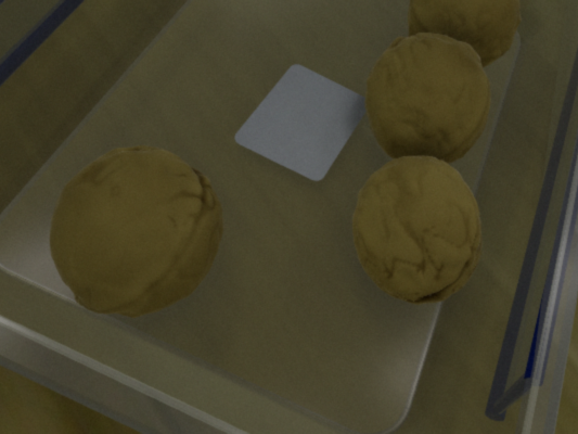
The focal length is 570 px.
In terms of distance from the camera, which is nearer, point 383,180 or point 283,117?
point 383,180

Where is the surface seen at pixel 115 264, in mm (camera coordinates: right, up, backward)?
(-36, -10, -119)

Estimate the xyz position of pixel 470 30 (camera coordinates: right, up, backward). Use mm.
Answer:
(58, 60, -180)

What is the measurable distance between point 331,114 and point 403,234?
2.63 inches

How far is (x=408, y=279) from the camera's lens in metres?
0.14

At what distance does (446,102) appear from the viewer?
0.15 m

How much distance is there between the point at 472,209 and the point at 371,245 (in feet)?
0.09

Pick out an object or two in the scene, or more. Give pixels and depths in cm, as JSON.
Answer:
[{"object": "walnut", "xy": [407, 214], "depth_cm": 13.8}]

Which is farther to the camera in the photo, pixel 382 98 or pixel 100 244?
pixel 382 98

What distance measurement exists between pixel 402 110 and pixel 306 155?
1.38 inches

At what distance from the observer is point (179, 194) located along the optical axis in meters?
0.12

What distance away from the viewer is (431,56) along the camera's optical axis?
15.9cm

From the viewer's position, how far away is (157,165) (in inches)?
4.92

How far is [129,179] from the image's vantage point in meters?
0.12

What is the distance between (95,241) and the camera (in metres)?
0.12

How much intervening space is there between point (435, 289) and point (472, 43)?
89mm

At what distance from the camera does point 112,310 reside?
5.00 inches
